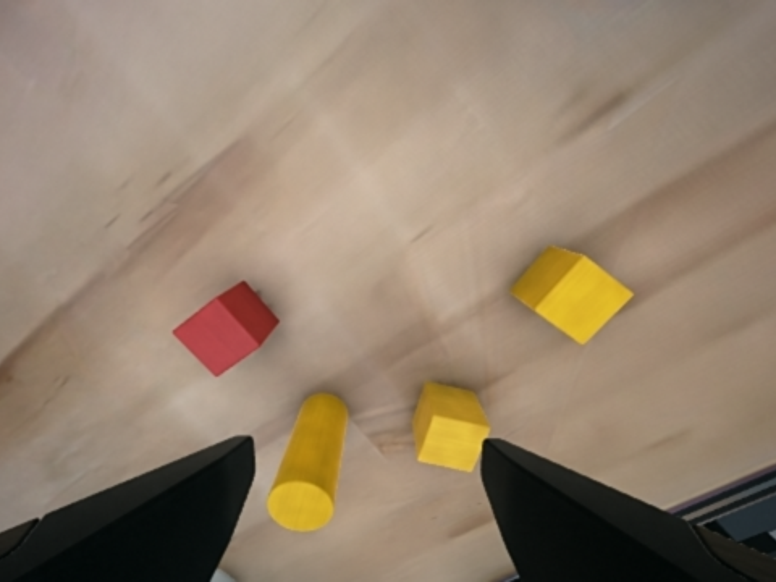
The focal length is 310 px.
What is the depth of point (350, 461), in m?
0.199
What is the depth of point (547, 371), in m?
0.175
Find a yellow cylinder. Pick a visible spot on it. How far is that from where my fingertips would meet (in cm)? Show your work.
Where the fingertips would meet: pixel (367, 449), depth ≈ 7.2 cm
Yellow cylinder: pixel (303, 487), depth ≈ 12.8 cm
Ahead = object depth - fingertip depth = 12.8 - 7.2 = 5.6 cm
Right of the fingertips ≈ -2.8 cm
Down from the fingertips ≈ 4.5 cm
Straight-line distance = √(ahead² + right² + down²) = √(5.6² + (-2.8)² + 4.5²) = 7.7 cm
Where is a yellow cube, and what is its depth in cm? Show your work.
Position in the image: (560, 293)
Opposite edges: (549, 321), (594, 262)
Size in pixels = √((594 - 549)² + (321 - 262)²) = 74 px
Physical size ≈ 3.0 cm
Depth = focal length × physical size / size in pixels = 310 × 3.0 / 74 = 12.6 cm
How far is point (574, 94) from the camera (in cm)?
13.4
